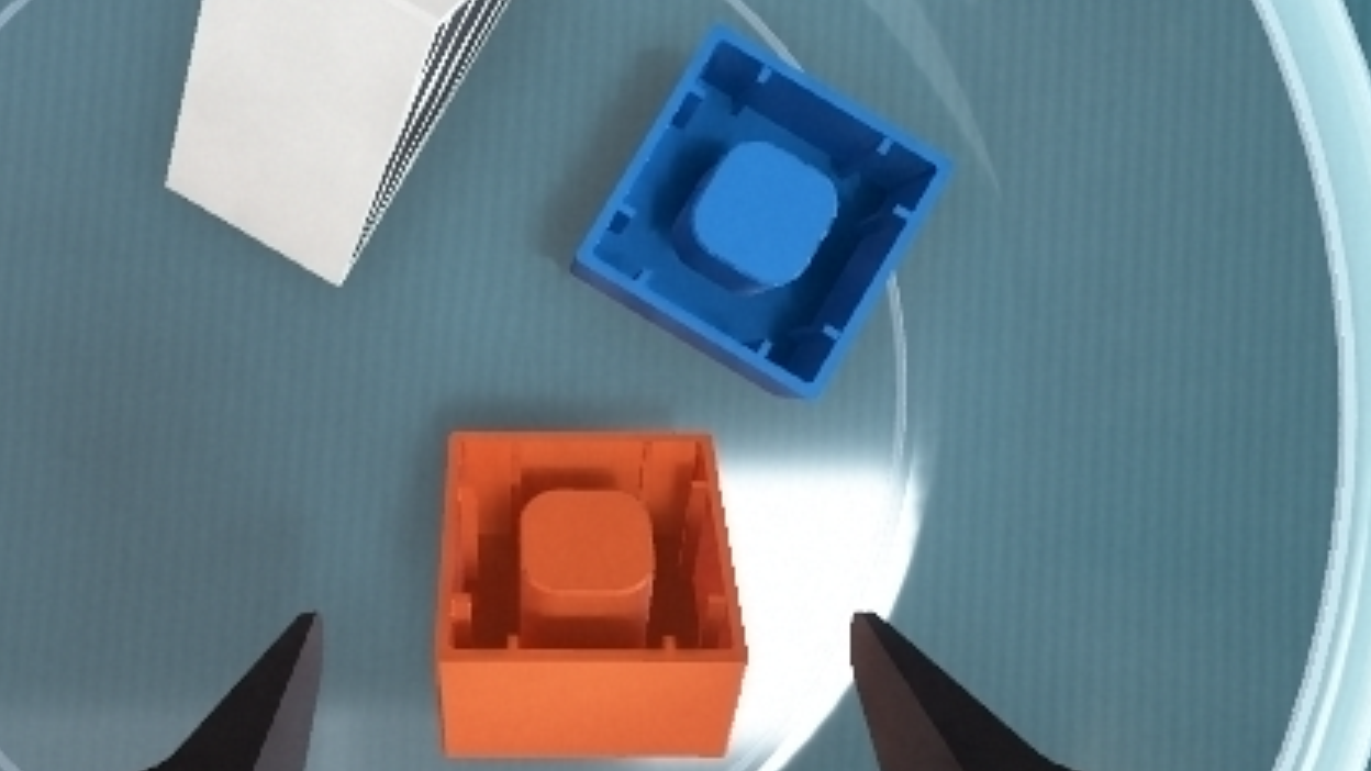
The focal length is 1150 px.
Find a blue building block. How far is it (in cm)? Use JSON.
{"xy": [822, 186], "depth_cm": 13.1}
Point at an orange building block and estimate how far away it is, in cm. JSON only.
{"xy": [578, 660], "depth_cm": 11.6}
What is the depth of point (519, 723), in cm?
12.3
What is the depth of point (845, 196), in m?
0.15
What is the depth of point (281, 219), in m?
0.15
